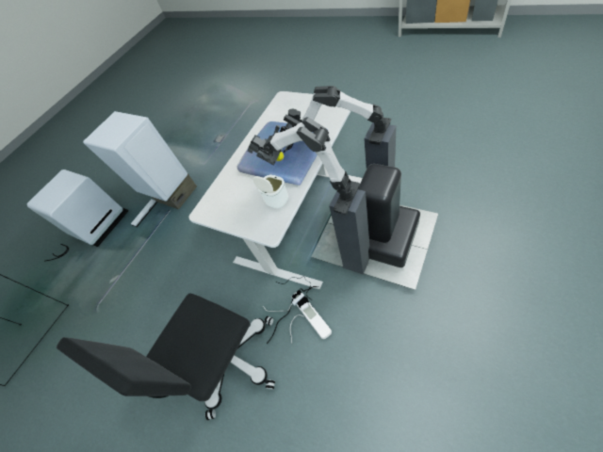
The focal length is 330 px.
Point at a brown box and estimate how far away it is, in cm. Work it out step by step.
Location: (173, 202)
Edges: (163, 204), (195, 183)
Apparent size = √((195 − 163)² + (204 − 183)²) = 38 px
Real size ≈ 33.0 cm
Distance from the camera = focal length × real size / apparent size = 330 × 33.0 / 38 = 286.6 cm
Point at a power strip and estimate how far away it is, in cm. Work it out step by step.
Location: (304, 309)
Edges: (294, 294), (328, 335)
Apparent size = √((328 − 294)² + (335 − 294)²) = 53 px
Real size ≈ 34.7 cm
Distance from the camera = focal length × real size / apparent size = 330 × 34.7 / 53 = 216.1 cm
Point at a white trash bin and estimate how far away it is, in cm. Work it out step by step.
Location: (272, 183)
Edges: (266, 176), (281, 207)
Apparent size = √((281 − 266)² + (207 − 176)²) = 34 px
Real size ≈ 18.4 cm
Distance from the camera = focal length × real size / apparent size = 330 × 18.4 / 34 = 178.6 cm
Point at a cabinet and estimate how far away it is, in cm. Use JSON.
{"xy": [126, 141], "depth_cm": 231.1}
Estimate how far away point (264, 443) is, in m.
1.792
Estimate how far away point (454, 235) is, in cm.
223.7
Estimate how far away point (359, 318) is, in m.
2.060
